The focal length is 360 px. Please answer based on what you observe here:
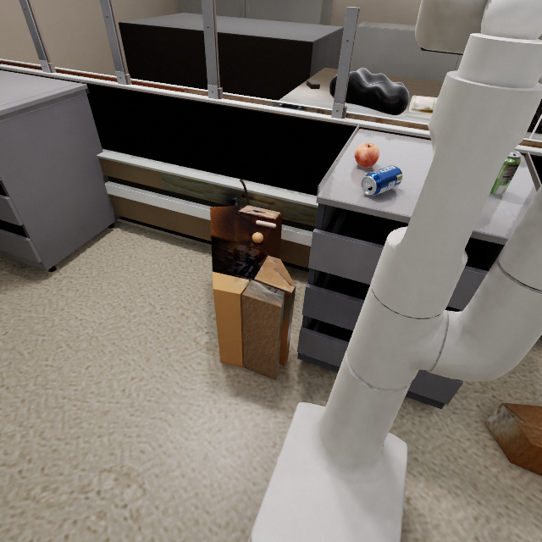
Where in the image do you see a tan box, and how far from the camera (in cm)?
[273,275], 136.5 cm

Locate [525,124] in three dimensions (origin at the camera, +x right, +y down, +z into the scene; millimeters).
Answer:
(312, -179, 436)

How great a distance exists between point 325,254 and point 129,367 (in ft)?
3.362

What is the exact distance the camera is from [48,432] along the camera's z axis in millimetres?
1342

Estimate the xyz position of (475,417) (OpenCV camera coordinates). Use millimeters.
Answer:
(829, 596, 1441)

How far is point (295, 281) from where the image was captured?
2.028 m

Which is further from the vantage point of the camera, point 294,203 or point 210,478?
point 294,203

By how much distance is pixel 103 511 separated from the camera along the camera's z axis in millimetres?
1157

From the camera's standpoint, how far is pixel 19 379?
150.3cm

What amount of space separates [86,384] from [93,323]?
1.140ft

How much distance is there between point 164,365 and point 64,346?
0.486 m

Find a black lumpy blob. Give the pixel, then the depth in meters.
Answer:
(361,93), 1.615 meters

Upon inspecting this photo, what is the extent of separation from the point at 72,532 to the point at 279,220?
4.511 feet

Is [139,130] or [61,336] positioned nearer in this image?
[61,336]

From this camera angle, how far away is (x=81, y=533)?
1109mm

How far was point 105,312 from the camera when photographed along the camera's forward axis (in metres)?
1.806

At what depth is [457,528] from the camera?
115.2cm

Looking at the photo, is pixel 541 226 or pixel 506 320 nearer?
pixel 541 226

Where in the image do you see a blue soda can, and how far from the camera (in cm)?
(368, 185), 102.1 cm

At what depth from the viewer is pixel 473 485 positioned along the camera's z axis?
4.102ft
